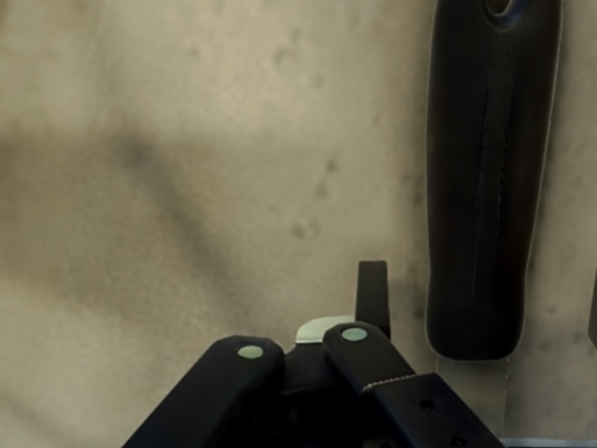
1. By how much should the gripper move forward to bring its tips level with pixel (399, 21) (centimeters)? Roughly is fine. Format: JSON
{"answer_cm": 2}
2. By how much should the gripper move forward to bring its tips level with pixel (11, 291) (centimeters)? Roughly is fine. Format: JSON
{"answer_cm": 2}
3. By how much should the gripper move forward to bring its tips level with pixel (225, 8) (centimeters)? Roughly is fine. Format: JSON
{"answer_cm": 2}
4. To line the hand up with pixel (399, 21), how far left or right, and how far up or down (centimeters)? Roughly is fine. Format: JSON Positive means right and down.
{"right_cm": -2, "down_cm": -7}
